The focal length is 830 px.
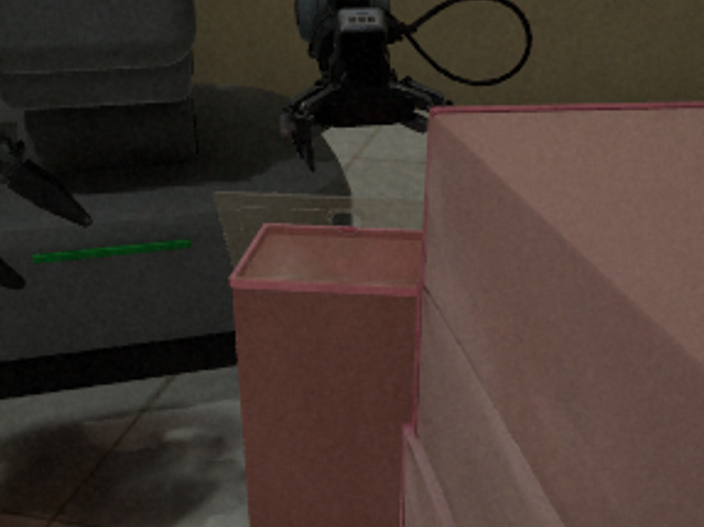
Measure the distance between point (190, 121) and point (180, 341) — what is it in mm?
260

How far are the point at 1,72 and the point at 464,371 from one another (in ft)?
1.999

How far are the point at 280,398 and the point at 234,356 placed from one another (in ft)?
0.915

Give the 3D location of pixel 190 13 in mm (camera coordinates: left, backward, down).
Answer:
(158, -810, -244)

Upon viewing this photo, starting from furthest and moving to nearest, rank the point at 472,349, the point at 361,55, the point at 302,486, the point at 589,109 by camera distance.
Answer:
1. the point at 302,486
2. the point at 361,55
3. the point at 589,109
4. the point at 472,349

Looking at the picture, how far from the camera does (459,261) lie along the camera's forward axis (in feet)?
1.441

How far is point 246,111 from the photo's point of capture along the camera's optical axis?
3.969 feet

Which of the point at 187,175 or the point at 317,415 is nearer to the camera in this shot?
the point at 317,415

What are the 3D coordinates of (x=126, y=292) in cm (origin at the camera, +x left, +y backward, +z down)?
(24.5, -93.1, 3.1)

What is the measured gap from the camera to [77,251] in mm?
899

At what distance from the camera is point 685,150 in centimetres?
41.4

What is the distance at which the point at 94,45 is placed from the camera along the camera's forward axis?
787 millimetres

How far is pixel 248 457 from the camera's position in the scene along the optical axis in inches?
29.70

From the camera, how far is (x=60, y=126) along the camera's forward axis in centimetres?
96.2

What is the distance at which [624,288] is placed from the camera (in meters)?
0.269

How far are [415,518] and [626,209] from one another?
1.027ft

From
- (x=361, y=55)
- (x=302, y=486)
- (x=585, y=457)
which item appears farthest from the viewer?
(x=302, y=486)

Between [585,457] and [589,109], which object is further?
[589,109]

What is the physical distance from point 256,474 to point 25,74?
451mm

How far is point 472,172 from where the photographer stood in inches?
16.07

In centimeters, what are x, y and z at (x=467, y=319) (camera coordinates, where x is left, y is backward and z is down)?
(-6.1, -43.4, 3.0)

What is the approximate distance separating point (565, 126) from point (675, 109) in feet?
0.309

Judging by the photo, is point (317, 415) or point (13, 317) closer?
point (317, 415)
